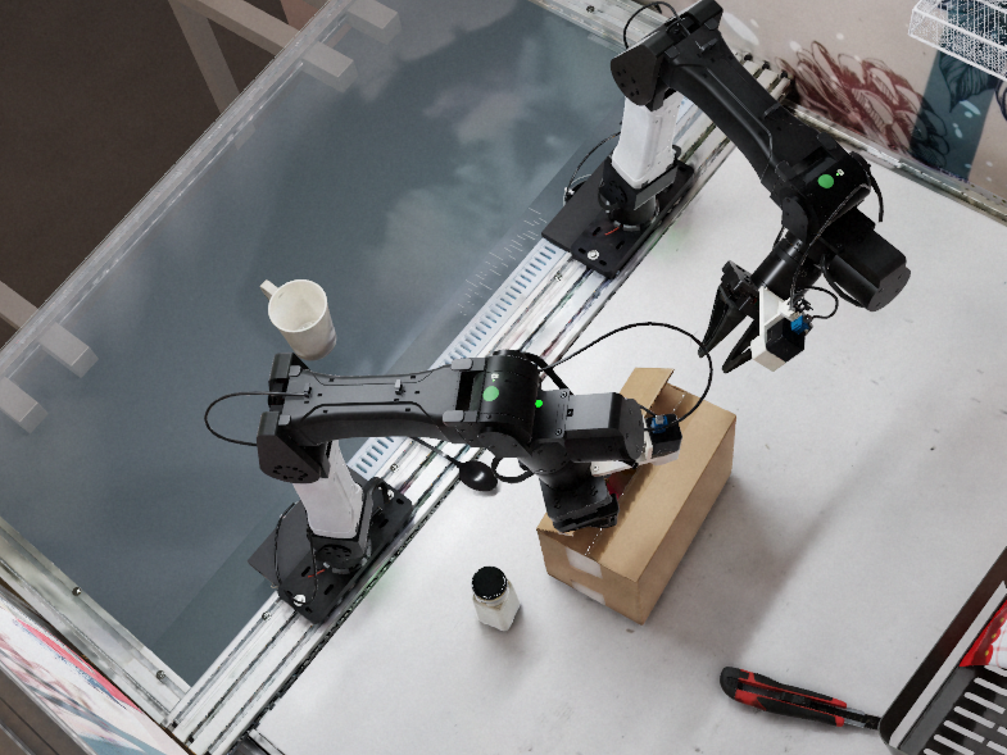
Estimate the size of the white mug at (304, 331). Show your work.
Actual size ~ 11.5 cm
Endpoints: (290, 282), (313, 360)
Apparent size = sqrt((313 - 290)**2 + (360 - 282)**2) = 81 px
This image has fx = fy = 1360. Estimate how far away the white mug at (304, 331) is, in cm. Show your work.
Depth = focal length * actual size / apparent size = 1360 * 11.5 / 81 = 193.1 cm
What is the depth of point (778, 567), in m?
1.63
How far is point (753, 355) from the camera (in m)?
1.41
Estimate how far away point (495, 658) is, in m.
1.65
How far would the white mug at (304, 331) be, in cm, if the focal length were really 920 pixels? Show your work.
Depth = focal length * actual size / apparent size = 920 * 11.5 / 81 = 130.6 cm
